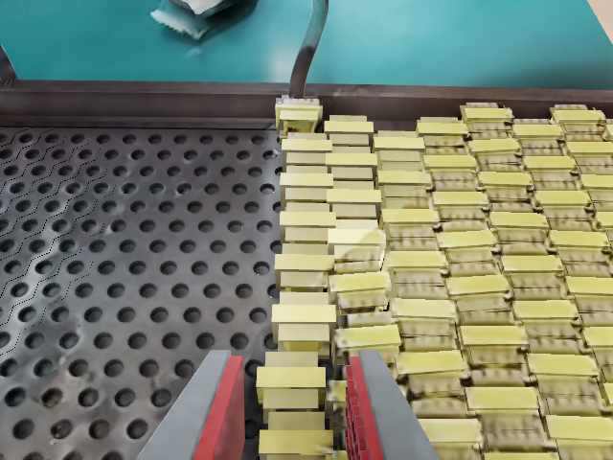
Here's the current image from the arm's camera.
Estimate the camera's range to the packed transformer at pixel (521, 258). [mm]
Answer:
166
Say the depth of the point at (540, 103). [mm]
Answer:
213
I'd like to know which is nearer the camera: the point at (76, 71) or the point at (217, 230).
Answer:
point at (217, 230)
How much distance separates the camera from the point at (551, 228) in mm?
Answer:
175
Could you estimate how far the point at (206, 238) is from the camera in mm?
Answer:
186
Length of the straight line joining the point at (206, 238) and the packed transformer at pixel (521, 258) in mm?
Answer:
101
